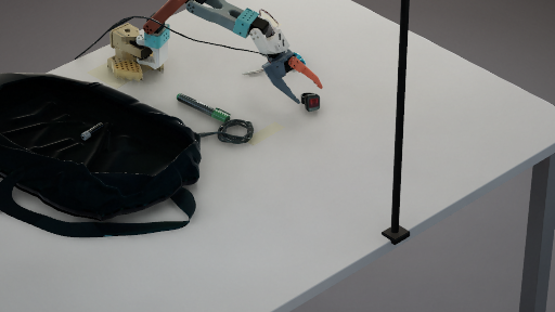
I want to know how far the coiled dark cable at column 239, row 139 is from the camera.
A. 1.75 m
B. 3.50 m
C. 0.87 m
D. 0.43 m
B

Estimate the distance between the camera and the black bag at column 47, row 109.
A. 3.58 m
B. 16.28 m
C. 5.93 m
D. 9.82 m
A

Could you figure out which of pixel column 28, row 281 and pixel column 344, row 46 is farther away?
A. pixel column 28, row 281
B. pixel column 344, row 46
B

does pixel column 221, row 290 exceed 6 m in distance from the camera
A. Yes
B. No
B

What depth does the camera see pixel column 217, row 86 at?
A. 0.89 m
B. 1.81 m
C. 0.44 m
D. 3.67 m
D

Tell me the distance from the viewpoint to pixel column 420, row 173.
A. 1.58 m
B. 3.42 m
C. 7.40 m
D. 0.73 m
B

